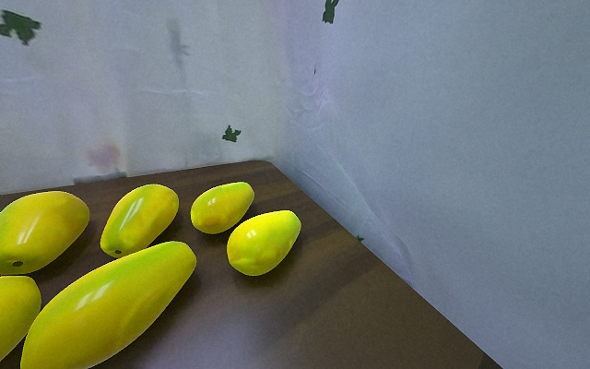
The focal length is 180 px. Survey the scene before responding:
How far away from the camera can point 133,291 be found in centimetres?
14.1

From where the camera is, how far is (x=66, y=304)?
12.2 cm

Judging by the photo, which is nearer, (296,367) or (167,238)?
(296,367)

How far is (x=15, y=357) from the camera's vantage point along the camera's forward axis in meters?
0.144

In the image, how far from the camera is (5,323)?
0.130 metres

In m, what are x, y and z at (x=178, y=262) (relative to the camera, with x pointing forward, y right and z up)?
(0.177, -0.114, -0.076)

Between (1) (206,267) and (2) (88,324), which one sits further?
(1) (206,267)

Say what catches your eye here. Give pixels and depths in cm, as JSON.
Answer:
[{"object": "yellow green papaya", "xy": [155, 216], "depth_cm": 23.5}]

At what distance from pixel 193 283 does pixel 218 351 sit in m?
0.077

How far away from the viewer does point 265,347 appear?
16.2 cm

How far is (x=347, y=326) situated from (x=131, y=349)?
193mm

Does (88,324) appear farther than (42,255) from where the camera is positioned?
No

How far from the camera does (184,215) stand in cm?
30.4

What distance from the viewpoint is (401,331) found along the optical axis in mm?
180

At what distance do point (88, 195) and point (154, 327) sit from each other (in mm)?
317

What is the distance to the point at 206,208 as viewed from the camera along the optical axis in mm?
236

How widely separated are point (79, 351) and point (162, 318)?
62mm

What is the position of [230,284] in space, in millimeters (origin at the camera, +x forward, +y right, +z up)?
(208, -74, -115)
